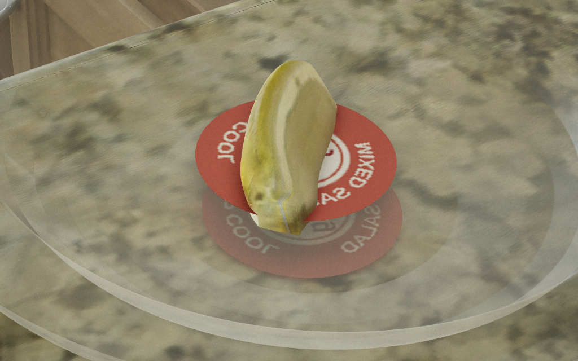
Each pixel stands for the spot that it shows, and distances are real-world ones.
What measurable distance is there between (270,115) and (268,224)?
0.088ft

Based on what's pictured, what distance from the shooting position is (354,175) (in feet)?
1.17

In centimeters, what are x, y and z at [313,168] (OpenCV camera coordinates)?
(0.6, -0.3, 35.5)

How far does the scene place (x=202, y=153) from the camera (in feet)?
1.19

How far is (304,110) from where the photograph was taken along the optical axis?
35.8 cm

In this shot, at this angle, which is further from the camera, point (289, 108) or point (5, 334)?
point (289, 108)

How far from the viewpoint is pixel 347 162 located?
36.1cm

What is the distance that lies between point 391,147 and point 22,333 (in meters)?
0.11

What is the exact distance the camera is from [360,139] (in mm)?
370

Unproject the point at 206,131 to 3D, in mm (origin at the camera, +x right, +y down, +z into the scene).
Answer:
(-22, -13, 369)

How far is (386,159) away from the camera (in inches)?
14.30

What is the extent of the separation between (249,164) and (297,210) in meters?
0.02

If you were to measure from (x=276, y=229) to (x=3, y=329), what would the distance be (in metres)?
0.07

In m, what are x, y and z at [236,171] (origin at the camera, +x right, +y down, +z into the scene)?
(-0.014, -0.002, 0.356)

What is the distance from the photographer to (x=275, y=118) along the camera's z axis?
0.34 meters

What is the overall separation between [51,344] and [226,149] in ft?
0.24

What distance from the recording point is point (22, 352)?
0.32 m

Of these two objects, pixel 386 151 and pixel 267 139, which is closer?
pixel 267 139

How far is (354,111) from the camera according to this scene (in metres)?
0.38
